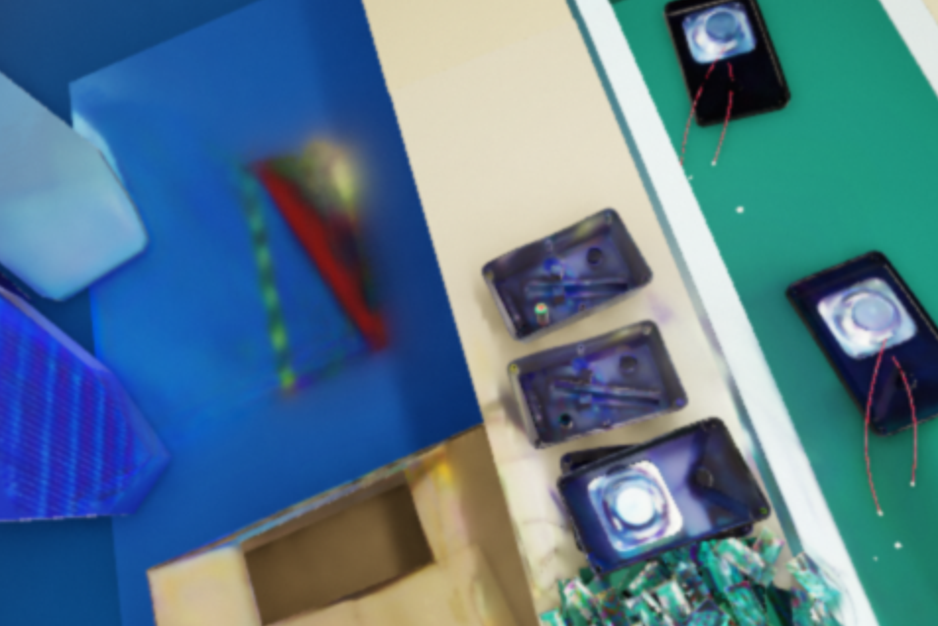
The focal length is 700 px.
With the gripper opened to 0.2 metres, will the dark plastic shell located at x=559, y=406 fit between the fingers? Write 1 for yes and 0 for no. 1
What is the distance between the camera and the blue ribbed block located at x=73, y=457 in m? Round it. I'd say 2.1 metres.
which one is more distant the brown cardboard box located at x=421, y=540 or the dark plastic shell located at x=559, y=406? The brown cardboard box is further.
